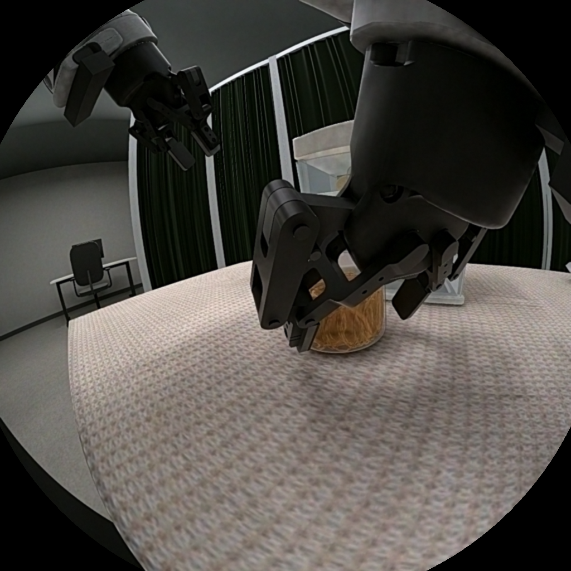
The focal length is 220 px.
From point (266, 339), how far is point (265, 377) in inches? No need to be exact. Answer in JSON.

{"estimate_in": 2}

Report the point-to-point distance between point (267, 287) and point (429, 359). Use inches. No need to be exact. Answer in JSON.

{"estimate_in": 5}

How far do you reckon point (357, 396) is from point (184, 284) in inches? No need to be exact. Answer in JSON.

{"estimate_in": 17}

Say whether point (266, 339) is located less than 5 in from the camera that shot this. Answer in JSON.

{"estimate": false}

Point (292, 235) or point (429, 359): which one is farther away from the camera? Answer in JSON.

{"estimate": "point (429, 359)"}

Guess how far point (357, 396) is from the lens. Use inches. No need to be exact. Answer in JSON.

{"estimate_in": 4}

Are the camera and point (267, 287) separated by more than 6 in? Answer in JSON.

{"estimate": false}

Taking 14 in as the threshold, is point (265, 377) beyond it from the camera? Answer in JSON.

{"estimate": false}

